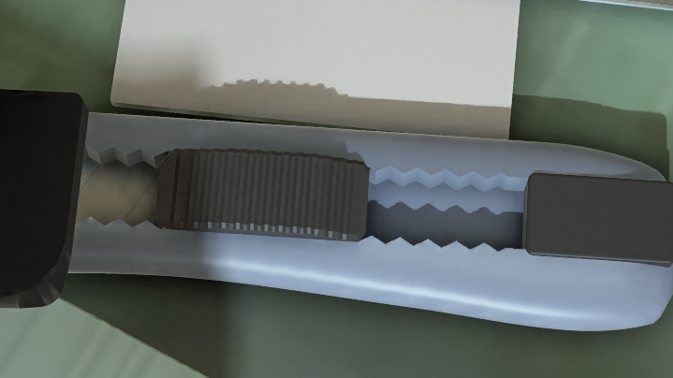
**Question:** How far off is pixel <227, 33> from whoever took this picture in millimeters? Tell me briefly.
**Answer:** 303 mm or so.

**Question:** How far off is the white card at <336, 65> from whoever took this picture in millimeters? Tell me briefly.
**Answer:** 301 mm or so.

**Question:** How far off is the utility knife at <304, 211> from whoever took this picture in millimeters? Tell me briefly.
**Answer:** 281 mm or so.

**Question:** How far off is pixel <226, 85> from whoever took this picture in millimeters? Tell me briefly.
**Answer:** 300 mm or so.

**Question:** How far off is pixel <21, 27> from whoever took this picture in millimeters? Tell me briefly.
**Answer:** 305 mm or so.

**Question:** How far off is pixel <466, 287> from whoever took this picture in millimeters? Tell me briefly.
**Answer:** 282 mm or so.

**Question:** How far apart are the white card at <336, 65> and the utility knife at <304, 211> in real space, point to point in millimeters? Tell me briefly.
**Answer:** About 32 mm.

